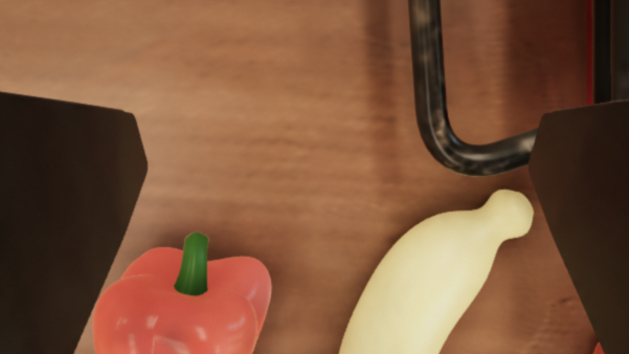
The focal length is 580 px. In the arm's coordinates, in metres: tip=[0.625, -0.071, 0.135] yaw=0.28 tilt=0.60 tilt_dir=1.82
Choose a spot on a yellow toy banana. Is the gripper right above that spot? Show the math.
Yellow toy banana: at (451, 245)
Where the gripper would land: (328, 101)
Gap right in the picture ≈ 0.035 m
Gap up in the picture ≈ -0.040 m
Picture right, in the arm's axes = (cos(yaw), sin(yaw)) = (cos(0.28), sin(0.28)) = (0.961, 0.276)
Picture up, in the arm's axes = (-sin(yaw), cos(yaw)) = (-0.276, 0.961)
Move = gap right × picture right + gap up × picture up = 0.035 × (0.961, 0.276) + (-0.040) × (-0.276, 0.961) = (0.045, -0.029) m
Target = tip + move = (0.625, -0.071) + (0.045, -0.029) = (0.670, -0.100) m
Length of the move = √(0.045² + (-0.029)²) = 0.054 m
Lined up (within 0.02 m)? 0.054 ≥ 0.02, so no
